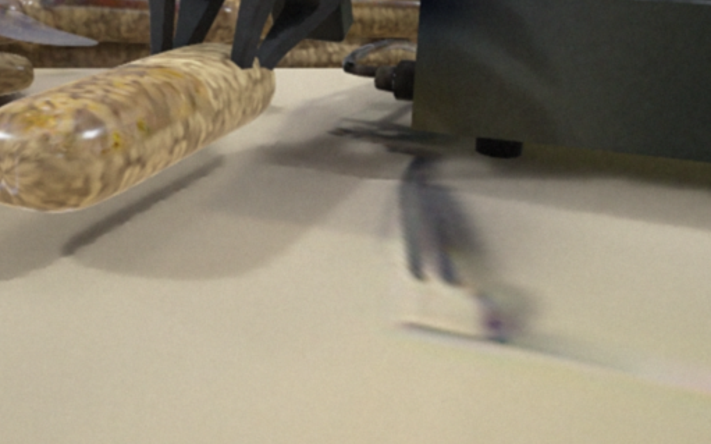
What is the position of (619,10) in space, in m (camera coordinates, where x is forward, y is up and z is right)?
(0.373, 0.091, 0.113)

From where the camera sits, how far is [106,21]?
22.68 inches

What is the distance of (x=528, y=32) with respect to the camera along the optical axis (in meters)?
0.385

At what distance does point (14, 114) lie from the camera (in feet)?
0.848

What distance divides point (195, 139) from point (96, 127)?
0.056 metres

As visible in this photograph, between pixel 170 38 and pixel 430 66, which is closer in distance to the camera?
pixel 170 38

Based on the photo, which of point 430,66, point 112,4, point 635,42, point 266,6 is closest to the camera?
point 266,6

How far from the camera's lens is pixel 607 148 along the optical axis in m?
0.394

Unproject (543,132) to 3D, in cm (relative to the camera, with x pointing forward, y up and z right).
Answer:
(39.9, 4.1, 8.6)

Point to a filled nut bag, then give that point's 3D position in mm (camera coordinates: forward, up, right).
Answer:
(173, 109), at (298, 39, -63)

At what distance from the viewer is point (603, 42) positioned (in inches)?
14.92

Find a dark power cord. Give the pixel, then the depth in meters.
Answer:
(369,70), 0.464 meters

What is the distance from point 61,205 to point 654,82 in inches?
10.07

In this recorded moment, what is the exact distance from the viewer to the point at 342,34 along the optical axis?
1.540ft

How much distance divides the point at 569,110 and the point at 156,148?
0.196 meters

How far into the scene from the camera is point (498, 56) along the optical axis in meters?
0.392

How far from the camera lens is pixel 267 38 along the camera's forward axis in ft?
1.238

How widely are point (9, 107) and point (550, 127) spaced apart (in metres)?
0.237

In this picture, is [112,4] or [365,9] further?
[365,9]
